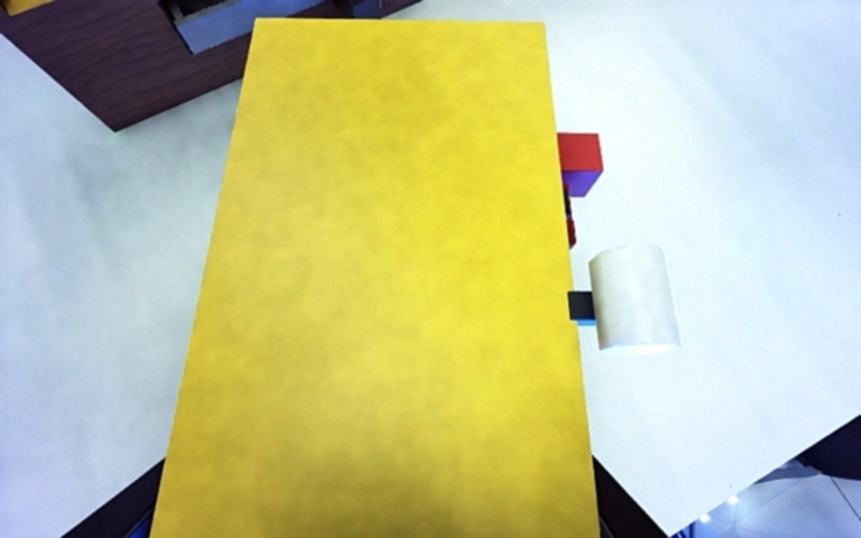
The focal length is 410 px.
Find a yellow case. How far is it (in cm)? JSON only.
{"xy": [383, 327], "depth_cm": 8.0}
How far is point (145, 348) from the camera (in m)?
0.148
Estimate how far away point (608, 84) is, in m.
0.192
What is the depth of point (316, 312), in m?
0.081
